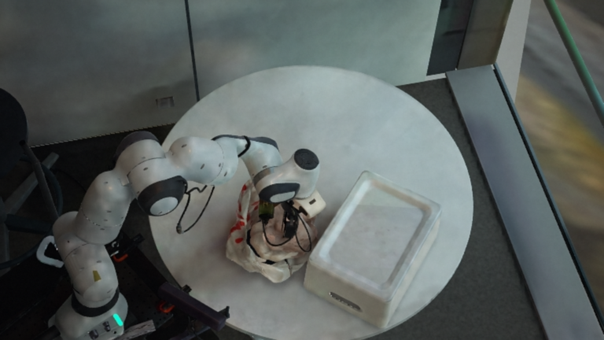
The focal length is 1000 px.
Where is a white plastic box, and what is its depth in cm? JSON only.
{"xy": [397, 243], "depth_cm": 285.7}
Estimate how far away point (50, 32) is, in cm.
355.4
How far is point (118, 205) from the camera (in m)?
2.356
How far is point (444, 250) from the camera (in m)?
3.026
